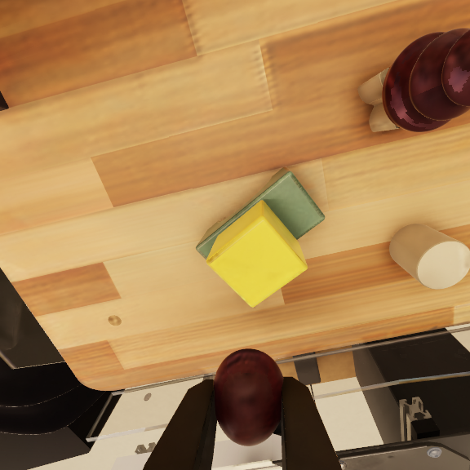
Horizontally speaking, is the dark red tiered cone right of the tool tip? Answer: yep
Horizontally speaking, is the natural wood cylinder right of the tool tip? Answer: yep
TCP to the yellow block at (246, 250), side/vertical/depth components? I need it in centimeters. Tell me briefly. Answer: It needs 0.0 centimetres to the left, 6.8 centimetres up and 0.7 centimetres forward.
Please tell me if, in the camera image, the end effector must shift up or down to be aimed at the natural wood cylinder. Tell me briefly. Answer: That's a move up.
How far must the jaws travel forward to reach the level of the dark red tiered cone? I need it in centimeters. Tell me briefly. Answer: 1.4 centimetres more.
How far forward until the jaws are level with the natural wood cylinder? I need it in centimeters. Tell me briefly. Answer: Still 3.6 centimetres.
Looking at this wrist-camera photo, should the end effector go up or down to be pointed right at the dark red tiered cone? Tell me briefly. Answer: Needs to go up.
